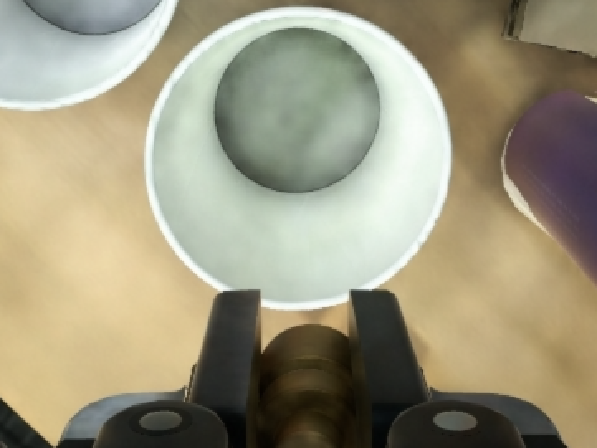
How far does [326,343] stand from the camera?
130mm

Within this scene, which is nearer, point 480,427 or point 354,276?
point 480,427

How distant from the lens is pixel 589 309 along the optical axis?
0.356 metres

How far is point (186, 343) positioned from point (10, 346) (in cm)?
6.4

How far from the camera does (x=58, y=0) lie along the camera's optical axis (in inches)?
12.50

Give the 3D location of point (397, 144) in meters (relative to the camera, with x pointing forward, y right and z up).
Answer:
(0.302, 0.031, 0.025)

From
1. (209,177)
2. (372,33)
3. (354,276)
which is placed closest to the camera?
(372,33)

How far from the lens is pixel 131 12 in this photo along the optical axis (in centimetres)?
31.9

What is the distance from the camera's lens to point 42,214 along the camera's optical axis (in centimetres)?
34.6

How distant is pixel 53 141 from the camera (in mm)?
339

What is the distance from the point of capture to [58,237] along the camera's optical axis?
348 millimetres

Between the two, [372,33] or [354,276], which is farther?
[354,276]

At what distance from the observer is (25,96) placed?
24.5cm

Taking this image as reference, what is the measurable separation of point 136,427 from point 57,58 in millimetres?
216

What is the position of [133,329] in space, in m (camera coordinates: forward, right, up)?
(0.358, -0.060, -0.039)

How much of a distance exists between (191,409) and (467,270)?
269 millimetres
